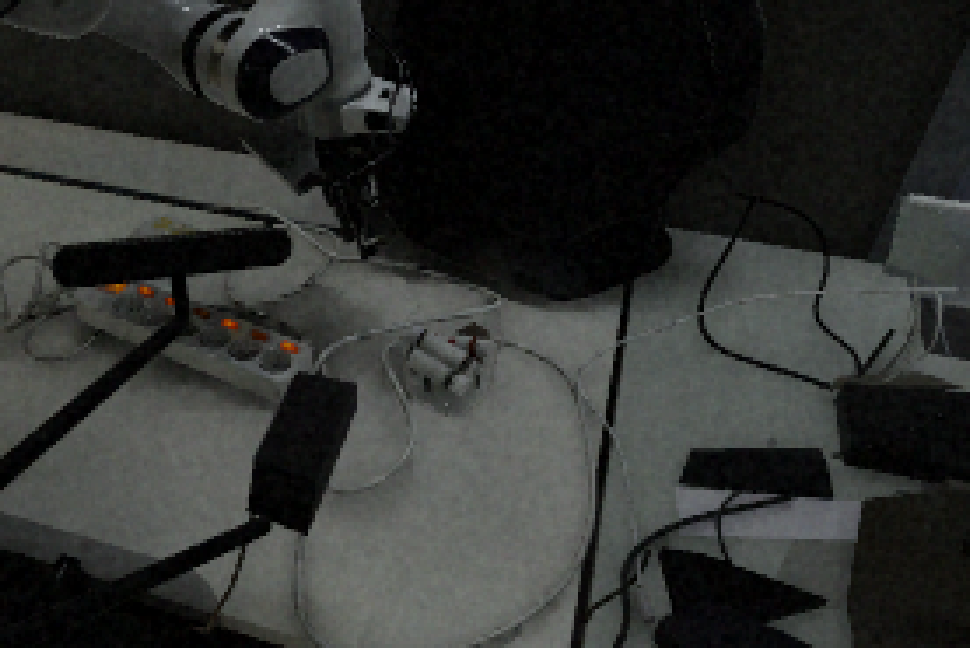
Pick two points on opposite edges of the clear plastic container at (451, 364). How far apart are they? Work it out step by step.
Real span ≈ 13.4 cm
Edge pixels: (451, 301), (451, 412)
Span in pixels = 412 − 301 = 111 px
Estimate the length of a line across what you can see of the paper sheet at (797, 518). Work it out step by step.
Real span ≈ 14.0 cm
Edge pixels: (721, 516), (861, 520)
Span in pixels = √((861 − 721)² + (520 − 516)²) = 140 px
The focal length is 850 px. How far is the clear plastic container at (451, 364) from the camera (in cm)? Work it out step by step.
Distance = focal length × real span ÷ span in pixels = 850 × 13.4 ÷ 111 = 102.6 cm
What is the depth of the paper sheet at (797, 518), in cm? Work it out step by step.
Distance = focal length × real span ÷ span in pixels = 850 × 14.0 ÷ 140 = 85.0 cm
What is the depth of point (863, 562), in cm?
79.8
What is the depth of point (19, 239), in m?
1.221
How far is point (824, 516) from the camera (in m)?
0.858
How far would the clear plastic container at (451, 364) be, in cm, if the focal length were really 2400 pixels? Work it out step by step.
Distance = focal length × real span ÷ span in pixels = 2400 × 13.4 ÷ 111 = 289.7 cm
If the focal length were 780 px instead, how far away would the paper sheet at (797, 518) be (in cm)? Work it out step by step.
Distance = focal length × real span ÷ span in pixels = 780 × 14.0 ÷ 140 = 78.0 cm
